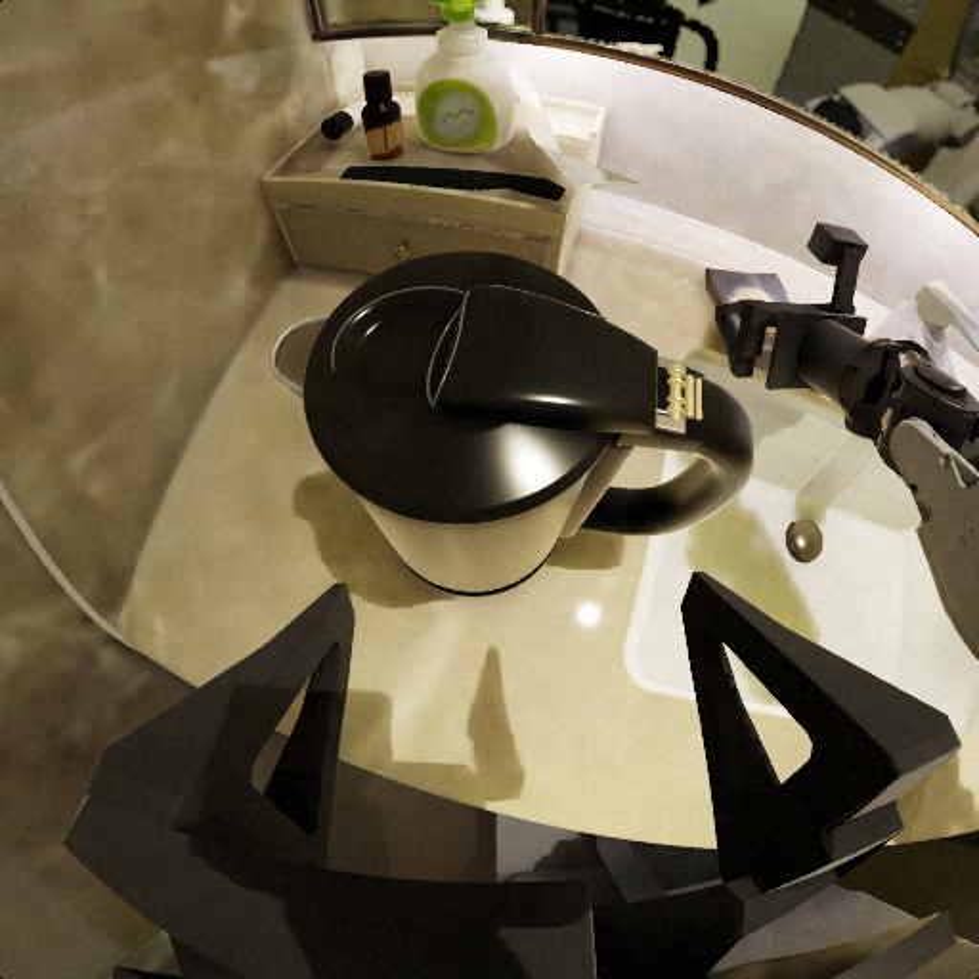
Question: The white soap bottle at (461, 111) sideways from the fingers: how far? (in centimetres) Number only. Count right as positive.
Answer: -3.0

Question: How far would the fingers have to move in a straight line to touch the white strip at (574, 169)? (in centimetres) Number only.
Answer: 27.2

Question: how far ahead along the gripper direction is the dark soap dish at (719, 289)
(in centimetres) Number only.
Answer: 33.5

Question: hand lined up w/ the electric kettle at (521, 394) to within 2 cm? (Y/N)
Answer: N

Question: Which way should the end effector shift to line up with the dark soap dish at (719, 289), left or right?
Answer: right

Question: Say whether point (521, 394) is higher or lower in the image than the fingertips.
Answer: higher

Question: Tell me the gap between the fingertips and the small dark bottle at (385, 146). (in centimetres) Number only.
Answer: 36.9

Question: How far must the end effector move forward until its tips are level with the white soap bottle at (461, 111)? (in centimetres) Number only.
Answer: 31.5

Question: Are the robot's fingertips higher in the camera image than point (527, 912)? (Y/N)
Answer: Y

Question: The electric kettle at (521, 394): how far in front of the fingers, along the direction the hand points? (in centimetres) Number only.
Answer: 4.7

